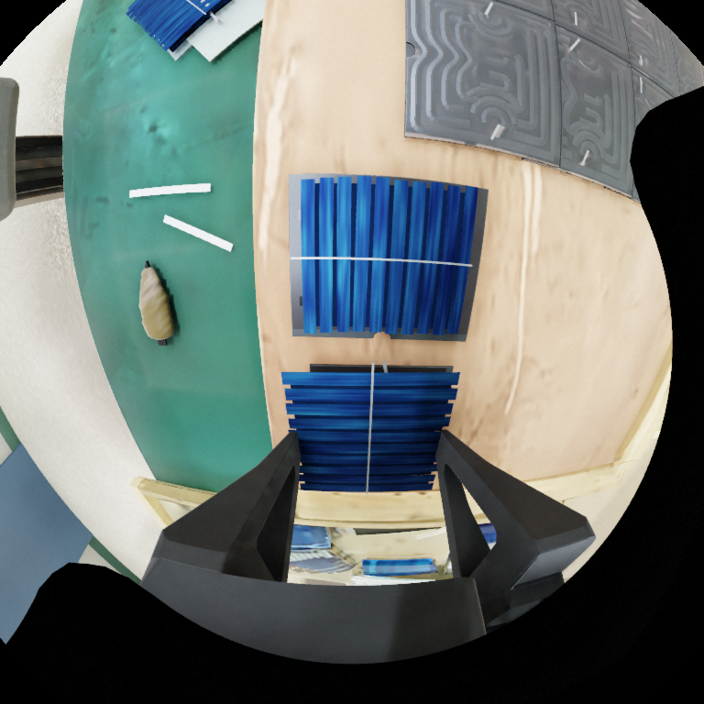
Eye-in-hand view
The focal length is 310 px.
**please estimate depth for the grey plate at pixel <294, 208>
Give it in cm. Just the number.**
11.1

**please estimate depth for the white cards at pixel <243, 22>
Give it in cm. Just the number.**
10.0

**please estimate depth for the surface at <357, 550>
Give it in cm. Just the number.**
32.7

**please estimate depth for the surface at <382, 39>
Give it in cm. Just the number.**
7.9

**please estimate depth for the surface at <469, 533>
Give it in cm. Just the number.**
9.9

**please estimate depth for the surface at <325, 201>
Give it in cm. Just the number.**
10.9

